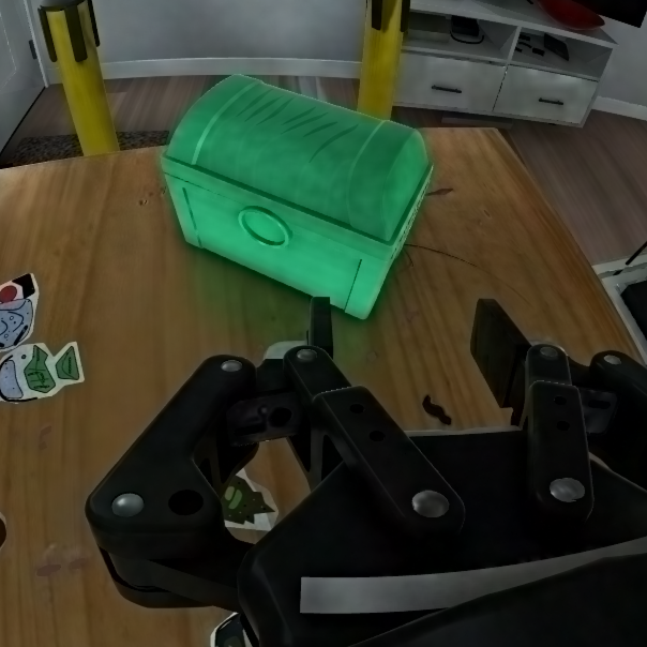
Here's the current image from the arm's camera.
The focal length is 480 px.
1. What distance is the green box located at [228, 164] from the robot's fingertips (m)? Number only.
0.125
2. How far the fingers are from the point at [32, 334] (m)? Number only.
0.221
3. Are my finger tips less than 0.3 m off from the point at [475, 295]?
Yes.
4. how far left right up down to get on the point at [35, 376]
In m, please. Number only. Use signs: + is left and down.
+0.190, +0.068
